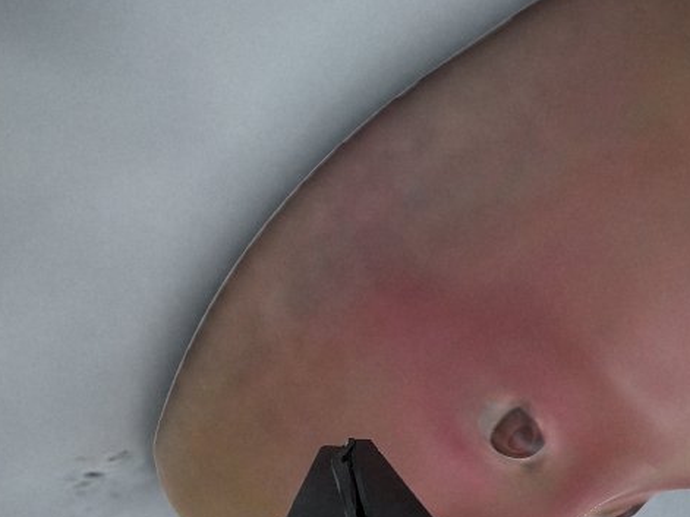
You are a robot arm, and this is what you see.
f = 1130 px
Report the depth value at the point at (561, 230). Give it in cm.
19.0
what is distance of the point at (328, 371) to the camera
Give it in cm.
21.1
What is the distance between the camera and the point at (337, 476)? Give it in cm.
14.4
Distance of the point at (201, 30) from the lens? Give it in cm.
18.2
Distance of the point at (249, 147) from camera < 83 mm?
No.
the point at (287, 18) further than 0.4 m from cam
No.
